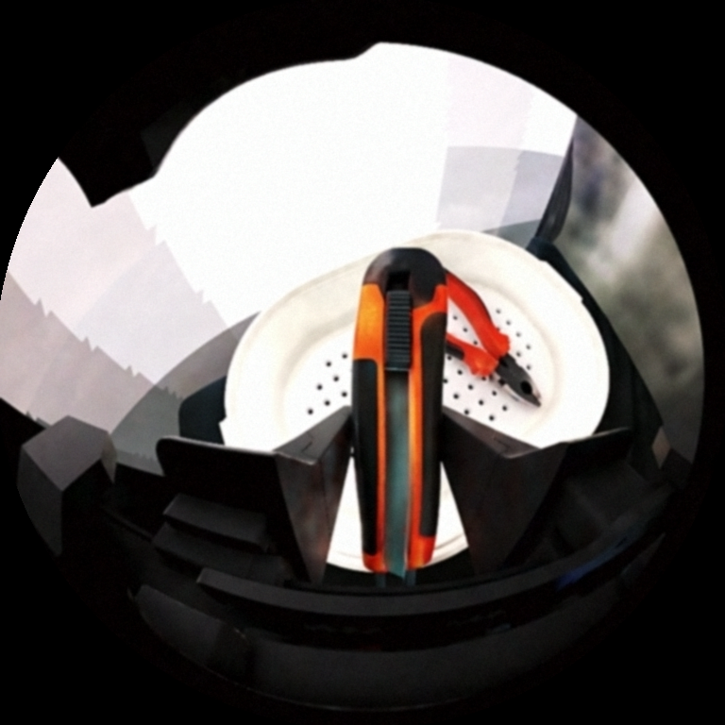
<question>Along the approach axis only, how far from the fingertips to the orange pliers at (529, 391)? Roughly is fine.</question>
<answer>~7 centimetres</answer>
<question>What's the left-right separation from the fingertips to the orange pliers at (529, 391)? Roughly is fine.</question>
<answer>13 centimetres right</answer>
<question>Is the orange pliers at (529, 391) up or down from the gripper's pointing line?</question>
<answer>down</answer>
